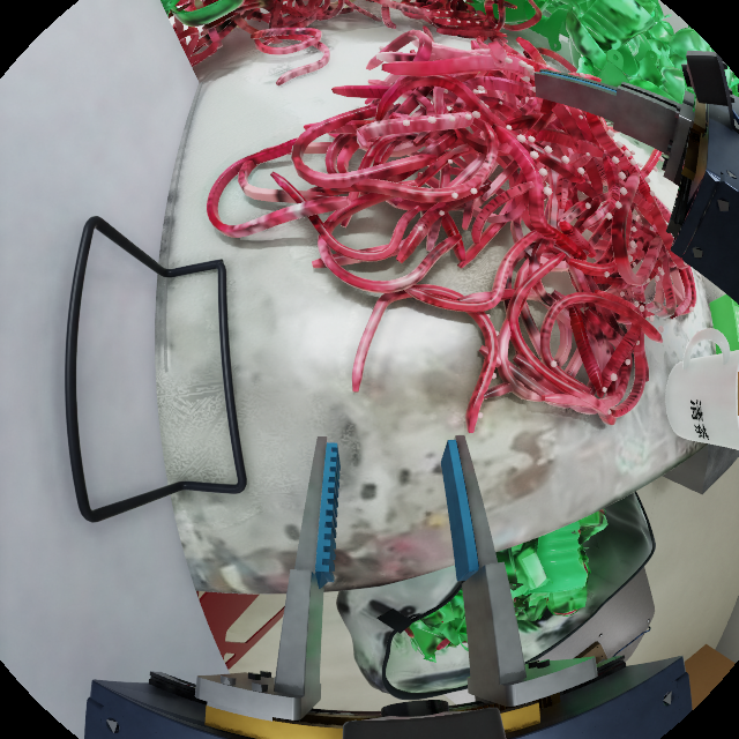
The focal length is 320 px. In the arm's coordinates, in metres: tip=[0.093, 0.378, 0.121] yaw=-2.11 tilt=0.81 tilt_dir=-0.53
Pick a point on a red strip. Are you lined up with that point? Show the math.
Red strip: pixel (483, 381)
Going straight down, the gripper lands at: (384, 433)
Offset right in the picture ≈ 0.056 m
Offset up in the picture ≈ 0.030 m
Picture right, in the arm's axes = (cos(yaw), sin(yaw)) = (cos(-2.11), sin(-2.11)) = (-0.513, -0.858)
Picture up, in the arm's axes = (-sin(yaw), cos(yaw)) = (0.858, -0.513)
Move = offset right × picture right + offset up × picture up = 0.056 × (-0.513, -0.858) + 0.030 × (0.858, -0.513) = (-0.003, -0.063) m
Goal = tip + move = (0.093, 0.378) + (-0.003, -0.063) = (0.090, 0.315) m
Distance to move = √((-0.003)² + (-0.063)²) = 0.063 m
Lined up (within 0.02 m)? 0.063 ≥ 0.02, so no
